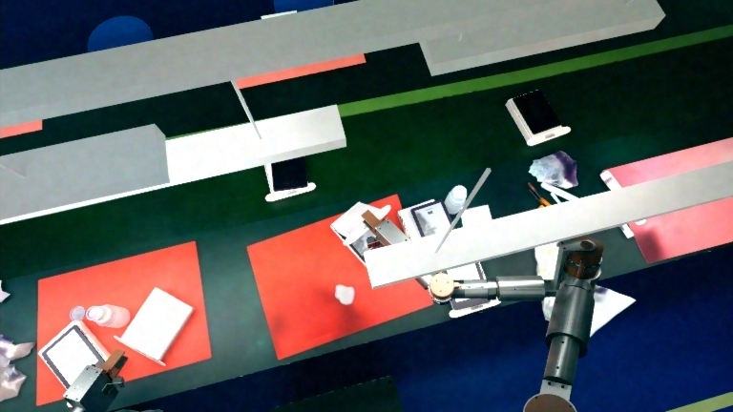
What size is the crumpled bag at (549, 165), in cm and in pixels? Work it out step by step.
True size ≈ 14.7 cm
Edges: (533, 161), (576, 173)
Size in the image = √((576 - 533)² + (173 - 161)²) = 45 px
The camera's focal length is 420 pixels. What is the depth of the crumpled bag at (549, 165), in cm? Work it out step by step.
Distance = focal length · true size / size in the image = 420 · 14.7 / 45 = 137.2 cm
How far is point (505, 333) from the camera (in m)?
1.996
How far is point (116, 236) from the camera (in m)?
1.377
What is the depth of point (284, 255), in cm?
135.5
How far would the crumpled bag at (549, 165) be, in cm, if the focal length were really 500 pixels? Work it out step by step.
Distance = focal length · true size / size in the image = 500 · 14.7 / 45 = 163.3 cm
